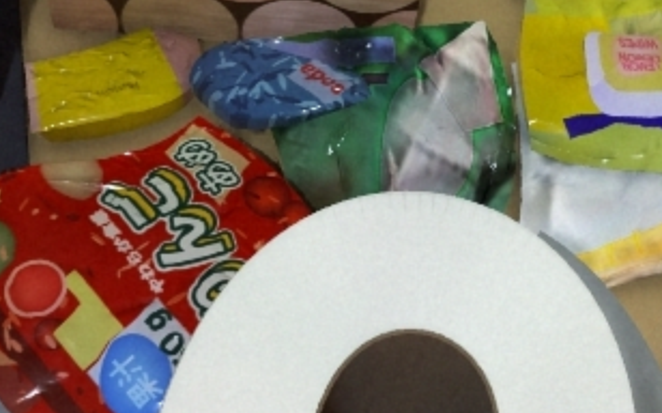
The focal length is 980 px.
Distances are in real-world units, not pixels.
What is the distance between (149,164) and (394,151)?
0.406 feet

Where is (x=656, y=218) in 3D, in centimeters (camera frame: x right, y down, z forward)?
(18.0, 0.7, 52.7)

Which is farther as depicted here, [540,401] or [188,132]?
[188,132]

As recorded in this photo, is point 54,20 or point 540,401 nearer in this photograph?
point 540,401

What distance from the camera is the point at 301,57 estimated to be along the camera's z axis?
1.777 ft

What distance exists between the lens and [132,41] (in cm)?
57.8

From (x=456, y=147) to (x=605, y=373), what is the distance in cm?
31.1

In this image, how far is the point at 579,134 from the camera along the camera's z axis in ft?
1.716

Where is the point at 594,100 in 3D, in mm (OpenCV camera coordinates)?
(147, -59, 532)

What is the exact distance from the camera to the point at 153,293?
456 millimetres

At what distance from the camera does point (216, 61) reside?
0.547 meters

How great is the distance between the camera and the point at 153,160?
0.496m

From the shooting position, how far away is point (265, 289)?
0.219 metres

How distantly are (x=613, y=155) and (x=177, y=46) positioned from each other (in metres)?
0.257

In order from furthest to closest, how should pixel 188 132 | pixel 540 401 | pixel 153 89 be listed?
pixel 153 89 → pixel 188 132 → pixel 540 401

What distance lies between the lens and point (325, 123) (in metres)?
0.529

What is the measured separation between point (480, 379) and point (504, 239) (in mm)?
34
